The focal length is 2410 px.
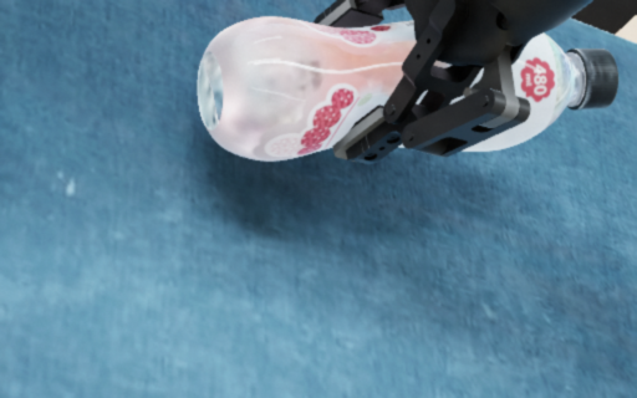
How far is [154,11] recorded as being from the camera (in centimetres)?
122.0

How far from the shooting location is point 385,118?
1126 mm

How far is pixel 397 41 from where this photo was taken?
1.151 m

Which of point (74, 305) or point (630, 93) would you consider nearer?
point (74, 305)

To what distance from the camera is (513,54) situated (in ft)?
3.592

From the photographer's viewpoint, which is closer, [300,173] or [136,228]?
[136,228]

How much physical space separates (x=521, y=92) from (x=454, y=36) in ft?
0.242

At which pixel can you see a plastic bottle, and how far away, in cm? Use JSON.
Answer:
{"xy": [278, 111], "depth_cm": 111.8}

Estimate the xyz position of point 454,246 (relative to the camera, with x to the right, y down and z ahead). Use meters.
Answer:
(0.070, 0.025, 1.245)

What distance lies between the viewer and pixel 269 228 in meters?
1.185

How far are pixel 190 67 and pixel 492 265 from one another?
0.618 ft

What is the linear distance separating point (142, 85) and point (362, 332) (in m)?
0.163

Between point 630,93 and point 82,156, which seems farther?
point 630,93

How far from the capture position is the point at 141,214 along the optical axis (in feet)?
3.763

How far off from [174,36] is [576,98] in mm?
205

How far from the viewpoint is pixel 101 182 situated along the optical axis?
114.4 centimetres

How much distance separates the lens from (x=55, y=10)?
1.186m

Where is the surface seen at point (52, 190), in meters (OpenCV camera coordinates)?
(-0.124, -0.004, 1.126)
